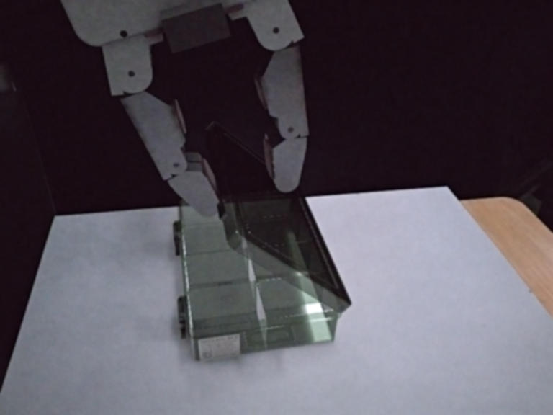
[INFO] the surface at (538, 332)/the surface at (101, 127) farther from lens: The surface at (101, 127)
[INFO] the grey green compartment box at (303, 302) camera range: 49 cm
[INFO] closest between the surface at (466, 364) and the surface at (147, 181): The surface at (466, 364)
